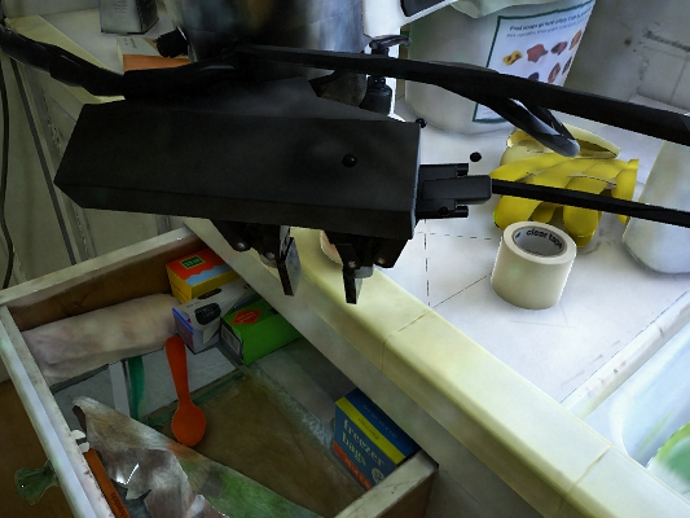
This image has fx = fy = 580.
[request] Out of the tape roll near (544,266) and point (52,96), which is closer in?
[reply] the tape roll near (544,266)
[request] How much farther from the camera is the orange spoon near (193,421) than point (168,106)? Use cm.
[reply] 35.7 cm
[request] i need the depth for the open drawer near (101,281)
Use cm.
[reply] 66.5 cm
